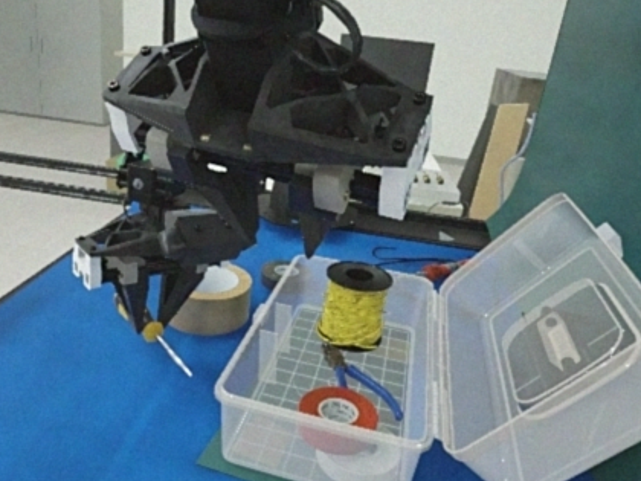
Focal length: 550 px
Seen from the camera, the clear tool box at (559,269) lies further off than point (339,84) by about 426 millimeters.
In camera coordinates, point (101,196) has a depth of 1042 millimeters.
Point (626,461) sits 511 millimeters from the camera.
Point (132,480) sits 445 millimeters from the camera.
